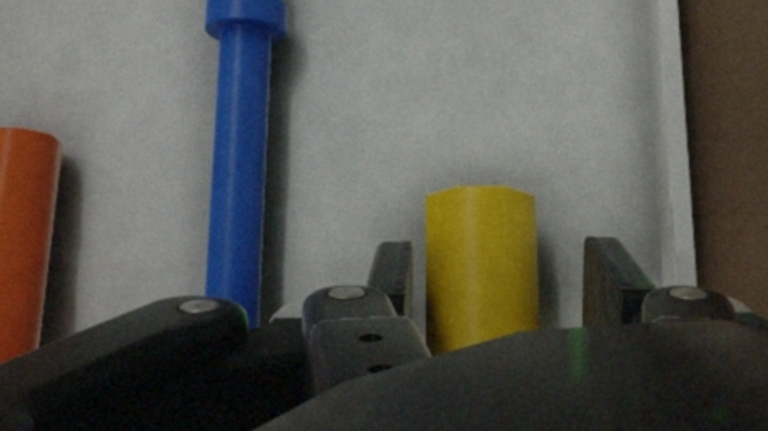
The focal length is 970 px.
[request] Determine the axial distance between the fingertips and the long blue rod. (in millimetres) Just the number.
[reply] 5
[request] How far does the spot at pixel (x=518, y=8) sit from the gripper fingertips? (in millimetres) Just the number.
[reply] 62
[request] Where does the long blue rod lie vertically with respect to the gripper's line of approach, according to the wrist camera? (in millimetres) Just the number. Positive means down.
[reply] -18
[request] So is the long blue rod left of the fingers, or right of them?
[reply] left
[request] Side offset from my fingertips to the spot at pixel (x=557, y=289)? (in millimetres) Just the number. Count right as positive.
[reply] 12
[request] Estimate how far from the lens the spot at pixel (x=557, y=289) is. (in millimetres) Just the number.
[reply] 188
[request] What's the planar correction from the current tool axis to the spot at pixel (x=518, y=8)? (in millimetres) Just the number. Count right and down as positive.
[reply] 6, -52
